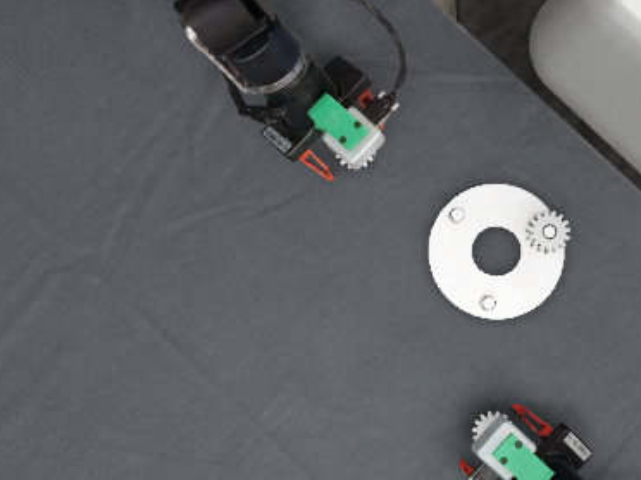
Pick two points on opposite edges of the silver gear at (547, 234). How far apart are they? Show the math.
Physical size ≈ 4.3 cm
Edges: (547, 211), (547, 254)
Apparent size = 254 - 211 = 43 px
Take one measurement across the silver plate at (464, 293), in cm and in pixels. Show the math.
Physical size ≈ 13.6 cm
Edges: (471, 189), (517, 316)
Apparent size = √((517 - 471)² + (316 - 189)²) = 135 px
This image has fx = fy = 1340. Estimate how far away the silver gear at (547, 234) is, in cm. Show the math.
Distance = focal length · physical size / apparent size = 1340 · 4.3 / 43 = 134.0 cm
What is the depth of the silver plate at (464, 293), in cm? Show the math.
Distance = focal length · physical size / apparent size = 1340 · 13.6 / 135 = 135.0 cm
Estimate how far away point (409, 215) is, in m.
1.371
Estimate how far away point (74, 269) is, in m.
1.369
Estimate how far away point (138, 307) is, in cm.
136.5
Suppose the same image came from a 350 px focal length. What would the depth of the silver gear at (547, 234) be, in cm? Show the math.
Distance = focal length · physical size / apparent size = 350 · 4.3 / 43 = 35.0 cm
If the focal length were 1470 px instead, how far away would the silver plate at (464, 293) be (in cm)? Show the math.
Distance = focal length · physical size / apparent size = 1470 · 13.6 / 135 = 148.1 cm
